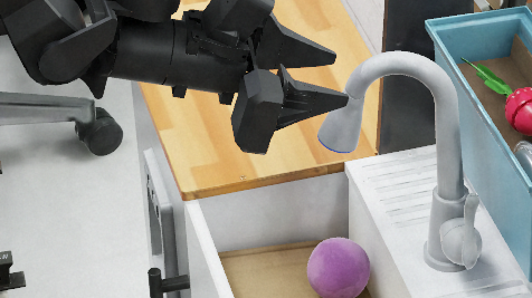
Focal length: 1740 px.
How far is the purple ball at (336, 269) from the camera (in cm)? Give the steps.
Actual span: about 6.0 cm
Edges: (307, 269), (369, 269)
Apparent span = 369 - 307 = 62 px
Depth = focal length * actual span / apparent span = 1740 * 6.0 / 62 = 168.4 cm
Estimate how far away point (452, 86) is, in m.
1.49
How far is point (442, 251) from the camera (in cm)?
157.2
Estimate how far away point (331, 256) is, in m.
1.67
